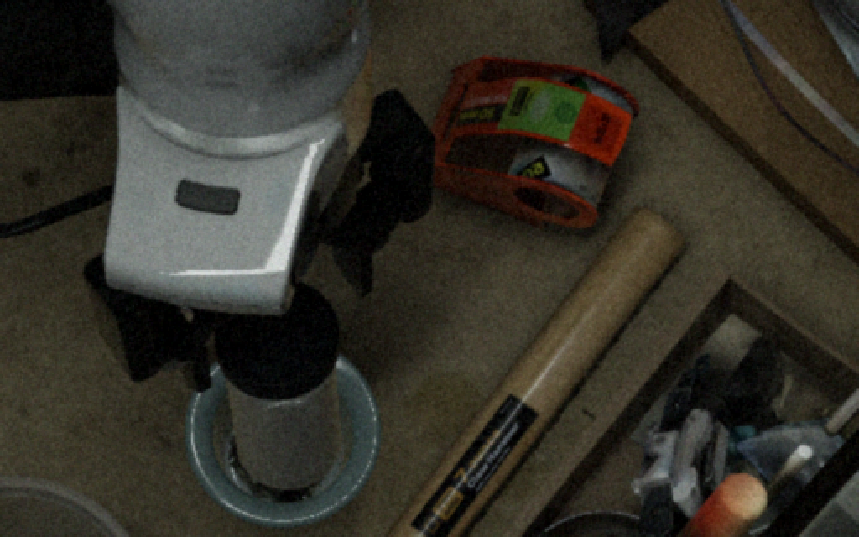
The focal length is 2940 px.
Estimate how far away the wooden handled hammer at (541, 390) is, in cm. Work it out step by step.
Real size: about 2.8 cm
Endpoints: (511, 367), (561, 405)
Size in pixels = sqrt((561 - 511)^2 + (405 - 367)^2) = 63 px
Depth = focal length * real size / size in pixels = 2940 * 2.8 / 63 = 130.7 cm
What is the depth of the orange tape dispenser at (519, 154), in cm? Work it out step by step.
Real size: about 7.4 cm
Endpoints: (498, 211), (555, 63)
Size in pixels = sqrt((555 - 498)^2 + (211 - 63)^2) = 159 px
Depth = focal length * real size / size in pixels = 2940 * 7.4 / 159 = 136.8 cm
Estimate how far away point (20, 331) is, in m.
1.31
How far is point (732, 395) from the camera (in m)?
1.30
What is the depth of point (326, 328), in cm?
118.5
